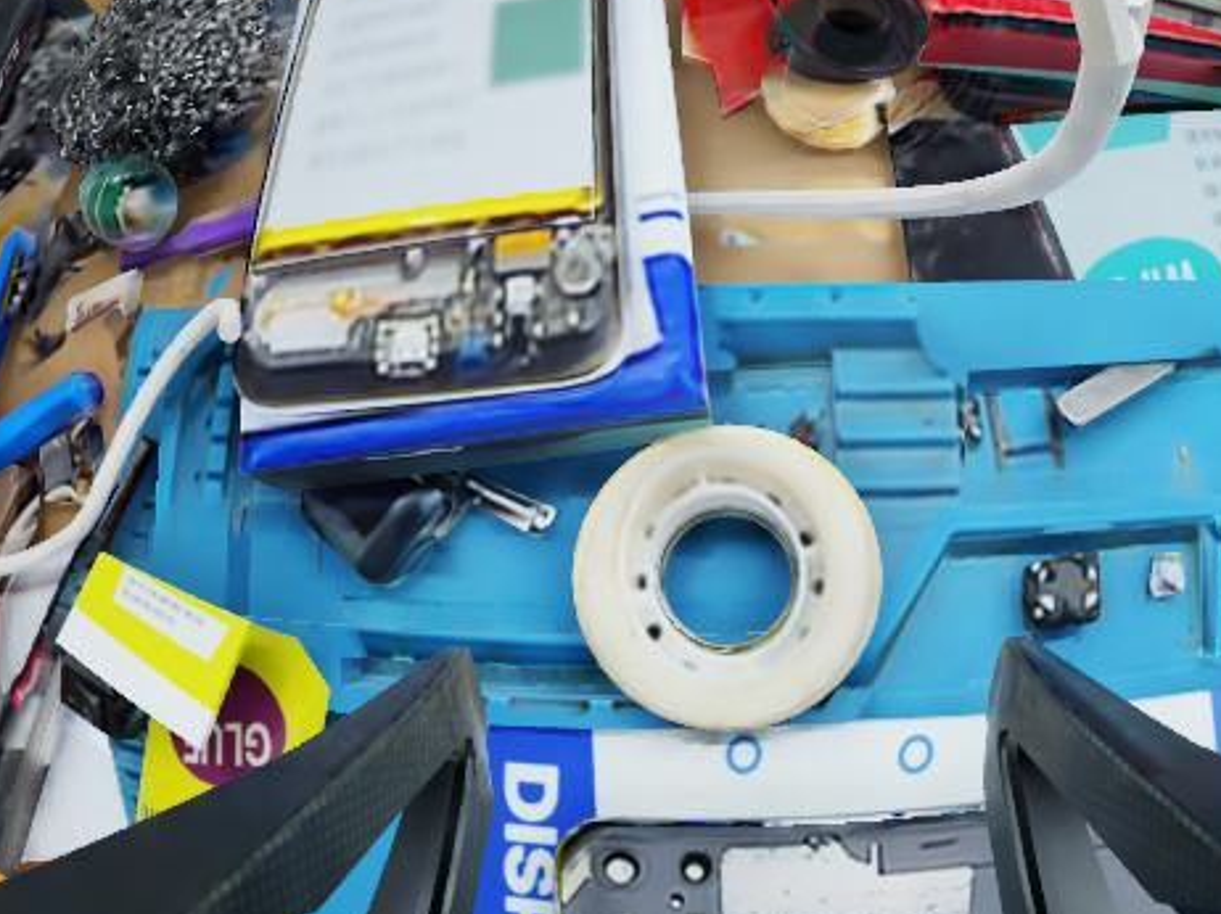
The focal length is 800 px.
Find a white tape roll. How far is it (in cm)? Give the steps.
Pixel: (796, 492)
Opposite edges: (573, 578), (882, 578)
Apparent size = 882 - 573 = 309 px
Physical size ≈ 5.3 cm
Distance from the camera = focal length * physical size / apparent size = 800 * 5.3 / 309 = 13.7 cm
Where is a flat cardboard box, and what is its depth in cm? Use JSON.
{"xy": [654, 212], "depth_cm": 14.4}
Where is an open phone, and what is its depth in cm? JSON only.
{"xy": [437, 1], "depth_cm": 15.3}
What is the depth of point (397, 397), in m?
0.128
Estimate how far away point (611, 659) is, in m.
0.129
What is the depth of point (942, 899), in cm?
12.2
